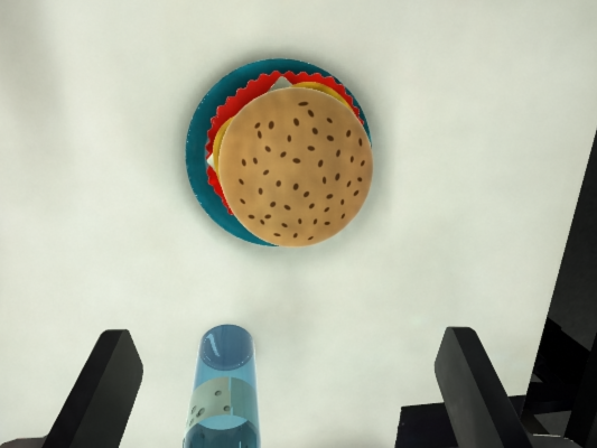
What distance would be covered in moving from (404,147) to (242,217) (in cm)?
11.4

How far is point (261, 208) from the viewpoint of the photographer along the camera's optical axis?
14.9 cm

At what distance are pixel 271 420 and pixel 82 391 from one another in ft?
0.71

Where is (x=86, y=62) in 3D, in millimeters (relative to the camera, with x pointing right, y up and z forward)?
(-102, 78, 180)

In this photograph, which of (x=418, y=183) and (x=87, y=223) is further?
(x=418, y=183)

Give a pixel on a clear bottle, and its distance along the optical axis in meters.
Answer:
[220, 417], 0.171 meters

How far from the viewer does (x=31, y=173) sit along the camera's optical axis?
0.632 ft

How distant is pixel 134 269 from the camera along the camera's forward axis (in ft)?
0.72

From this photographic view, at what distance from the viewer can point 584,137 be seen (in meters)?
0.23

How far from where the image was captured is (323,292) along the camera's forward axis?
0.24 metres

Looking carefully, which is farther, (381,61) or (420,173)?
(420,173)

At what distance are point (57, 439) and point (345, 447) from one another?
267 millimetres

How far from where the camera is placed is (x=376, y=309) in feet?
0.83

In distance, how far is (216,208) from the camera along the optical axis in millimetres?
204

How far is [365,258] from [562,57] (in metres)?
0.16

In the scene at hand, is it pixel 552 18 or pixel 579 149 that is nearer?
pixel 552 18

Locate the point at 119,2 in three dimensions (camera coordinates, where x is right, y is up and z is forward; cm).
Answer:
(-8.3, 10.3, 17.4)

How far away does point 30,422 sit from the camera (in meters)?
0.24

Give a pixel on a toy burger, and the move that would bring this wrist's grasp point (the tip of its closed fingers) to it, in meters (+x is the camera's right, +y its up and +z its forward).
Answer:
(298, 186), offset (0.003, 0.042, 0.027)
